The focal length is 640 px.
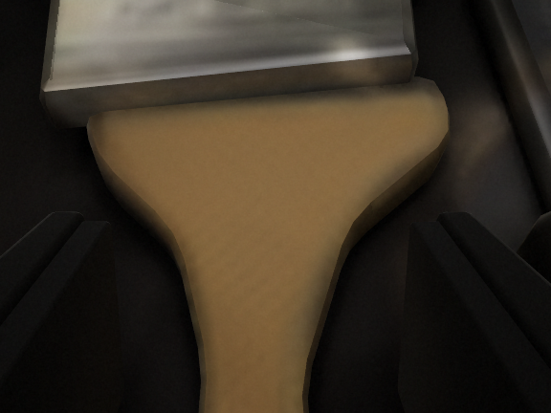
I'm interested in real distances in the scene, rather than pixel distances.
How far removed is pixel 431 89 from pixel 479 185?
0.061 feet

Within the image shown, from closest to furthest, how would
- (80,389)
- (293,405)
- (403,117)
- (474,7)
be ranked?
(80,389)
(293,405)
(403,117)
(474,7)

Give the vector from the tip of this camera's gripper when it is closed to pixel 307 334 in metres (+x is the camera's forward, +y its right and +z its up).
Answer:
(0.010, 0.006, -0.005)

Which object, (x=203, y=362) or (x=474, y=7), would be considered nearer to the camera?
(x=203, y=362)

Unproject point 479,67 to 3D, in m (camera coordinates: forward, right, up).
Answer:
(0.124, 0.039, 0.027)

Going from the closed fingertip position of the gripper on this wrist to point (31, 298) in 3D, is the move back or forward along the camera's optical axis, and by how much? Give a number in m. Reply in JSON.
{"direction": "back", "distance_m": 0.022}

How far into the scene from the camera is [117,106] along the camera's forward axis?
0.330ft

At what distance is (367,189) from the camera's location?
0.10 meters

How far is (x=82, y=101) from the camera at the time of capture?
0.323 ft

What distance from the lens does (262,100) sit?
0.10 metres

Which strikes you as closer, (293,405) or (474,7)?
(293,405)

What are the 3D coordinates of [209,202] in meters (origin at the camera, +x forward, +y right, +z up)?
(0.094, -0.010, 0.001)

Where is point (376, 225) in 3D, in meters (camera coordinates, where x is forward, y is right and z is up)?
(0.105, 0.017, -0.003)

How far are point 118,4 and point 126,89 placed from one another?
0.057 ft

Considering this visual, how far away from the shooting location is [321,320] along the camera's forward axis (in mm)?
88

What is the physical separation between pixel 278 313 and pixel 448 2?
82 mm

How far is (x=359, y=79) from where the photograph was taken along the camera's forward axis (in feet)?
0.34

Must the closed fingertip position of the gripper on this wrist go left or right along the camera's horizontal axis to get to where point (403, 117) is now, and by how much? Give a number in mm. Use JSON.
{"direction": "right", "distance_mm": 22}

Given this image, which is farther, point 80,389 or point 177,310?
point 177,310

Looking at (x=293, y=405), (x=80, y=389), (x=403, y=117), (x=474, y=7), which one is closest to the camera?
(x=80, y=389)

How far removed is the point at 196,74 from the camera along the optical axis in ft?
0.32

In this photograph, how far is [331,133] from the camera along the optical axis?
0.10 m

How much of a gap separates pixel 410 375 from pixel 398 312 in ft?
0.09

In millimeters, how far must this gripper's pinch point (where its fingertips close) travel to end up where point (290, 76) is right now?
41

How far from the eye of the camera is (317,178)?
0.10m

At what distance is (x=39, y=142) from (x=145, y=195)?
0.102 ft

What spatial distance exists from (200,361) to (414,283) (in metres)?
0.03
